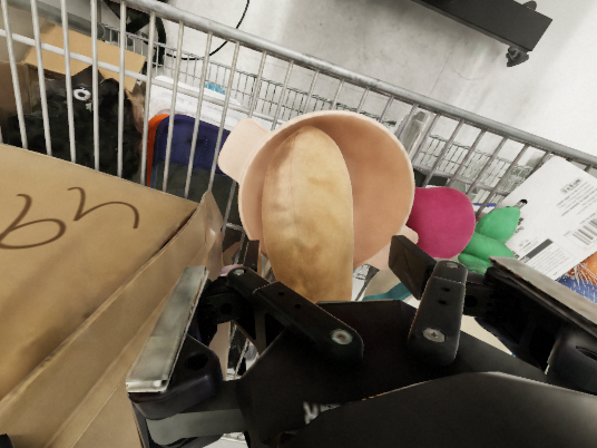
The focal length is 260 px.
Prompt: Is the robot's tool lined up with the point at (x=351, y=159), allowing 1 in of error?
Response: no

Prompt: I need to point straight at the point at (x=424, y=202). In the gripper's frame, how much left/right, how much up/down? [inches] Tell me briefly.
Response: Move 3.3 in right and 0.8 in up.

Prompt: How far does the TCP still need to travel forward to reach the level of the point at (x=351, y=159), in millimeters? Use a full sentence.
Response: The approach depth from the fingertips to the point at (x=351, y=159) is about 63 mm.

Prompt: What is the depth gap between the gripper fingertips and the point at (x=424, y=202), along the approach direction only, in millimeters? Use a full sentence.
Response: The along-axis distance from the fingertips to the point at (x=424, y=202) works out to 34 mm.

